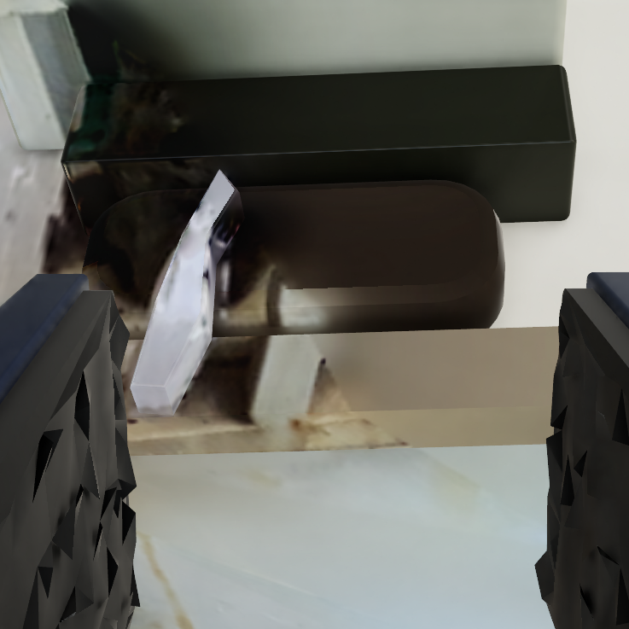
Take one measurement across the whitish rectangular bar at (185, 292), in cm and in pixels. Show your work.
Physical span ≈ 2.6 cm
Opposite edges: (161, 285), (214, 301)
Span in pixels = √((214 − 161)² + (301 − 285)²) = 55 px
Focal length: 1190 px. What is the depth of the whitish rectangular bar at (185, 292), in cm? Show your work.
Depth = focal length × physical span ÷ span in pixels = 1190 × 2.6 ÷ 55 = 56.3 cm
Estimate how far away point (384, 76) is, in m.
0.647
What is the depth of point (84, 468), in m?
0.071
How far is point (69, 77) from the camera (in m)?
0.666
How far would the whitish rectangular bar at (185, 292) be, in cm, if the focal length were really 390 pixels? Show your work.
Depth = focal length × physical span ÷ span in pixels = 390 × 2.6 ÷ 55 = 18.4 cm
